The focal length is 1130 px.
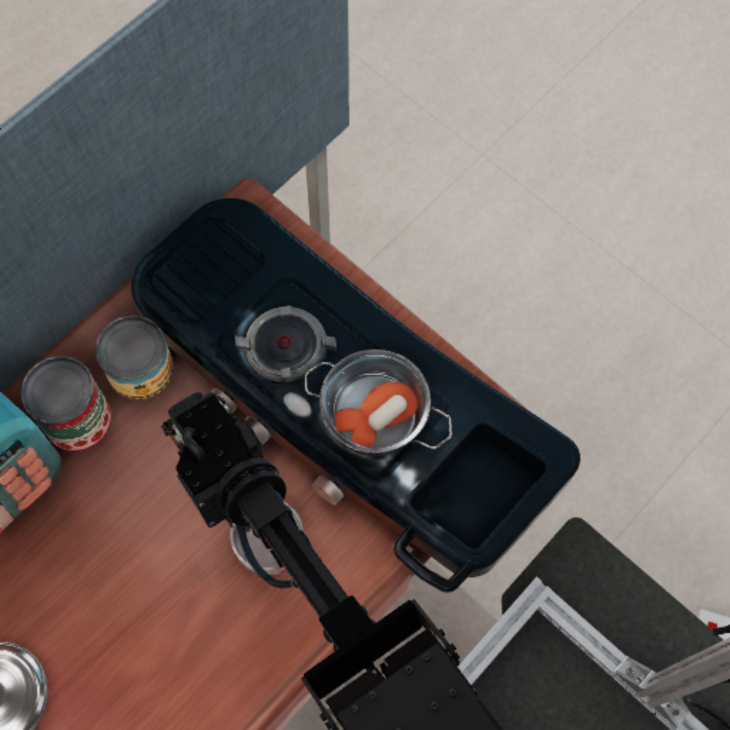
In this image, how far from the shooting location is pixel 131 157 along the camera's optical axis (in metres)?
1.012

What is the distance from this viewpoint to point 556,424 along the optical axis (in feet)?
5.926

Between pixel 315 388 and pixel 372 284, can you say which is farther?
pixel 372 284

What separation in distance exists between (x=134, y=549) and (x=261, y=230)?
0.330 meters

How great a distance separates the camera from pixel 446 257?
6.286ft

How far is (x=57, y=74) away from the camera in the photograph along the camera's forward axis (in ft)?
6.718

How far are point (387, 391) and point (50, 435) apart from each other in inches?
12.26

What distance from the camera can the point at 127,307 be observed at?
3.705 ft

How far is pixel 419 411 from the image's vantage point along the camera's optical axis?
1.029 metres

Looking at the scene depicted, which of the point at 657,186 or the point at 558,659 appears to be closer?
the point at 558,659

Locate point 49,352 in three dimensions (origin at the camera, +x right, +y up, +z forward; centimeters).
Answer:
(-31.0, 1.2, 111.1)

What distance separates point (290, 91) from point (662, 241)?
38.22 inches

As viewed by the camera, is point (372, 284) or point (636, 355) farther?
point (636, 355)

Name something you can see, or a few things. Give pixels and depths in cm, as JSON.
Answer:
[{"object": "pineapple can", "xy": [136, 354], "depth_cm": 105.4}, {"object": "orange toy", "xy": [381, 405], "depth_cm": 102.4}, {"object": "silver pot", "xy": [362, 368], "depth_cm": 104.0}, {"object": "tomato sauce can", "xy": [83, 415], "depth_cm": 100.8}]

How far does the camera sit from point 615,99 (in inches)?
80.27

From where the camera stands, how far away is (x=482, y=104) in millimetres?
2032

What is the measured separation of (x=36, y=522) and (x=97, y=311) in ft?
0.716

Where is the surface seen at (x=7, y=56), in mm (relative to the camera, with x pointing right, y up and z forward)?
(-652, 563, 2062)
